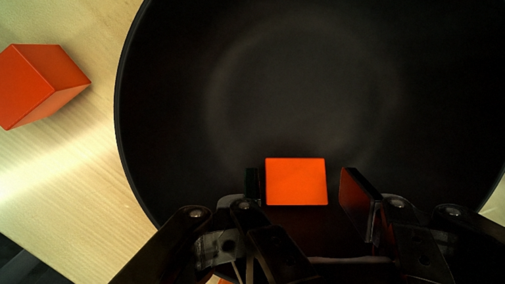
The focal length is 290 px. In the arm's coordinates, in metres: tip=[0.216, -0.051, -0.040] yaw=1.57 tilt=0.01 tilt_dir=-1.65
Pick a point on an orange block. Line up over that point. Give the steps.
Orange block: pixel (279, 177)
Spot straight below the gripper: (294, 176)
Error right in the image ≈ -0.009 m
Error up in the image ≈ -0.001 m
Image right, in the arm's axes = (cos(yaw), sin(yaw)) = (cos(1.57), sin(1.57)) = (0.001, 1.000)
Image up, in the arm's axes = (-sin(yaw), cos(yaw)) = (-1.000, 0.001)
Move = error right × image right + error up × image up = -0.009 × (0.001, 1.000) + (-0.001) × (-1.000, 0.001) = (0.001, -0.009) m
New position = tip + move = (0.216, -0.051) + (0.001, -0.009) = (0.217, -0.060) m
Distance to move = √(0.001² + (-0.009)²) = 0.009 m
Lined up to begin with (within 0.02 m)? 0.009 < 0.02, so yes
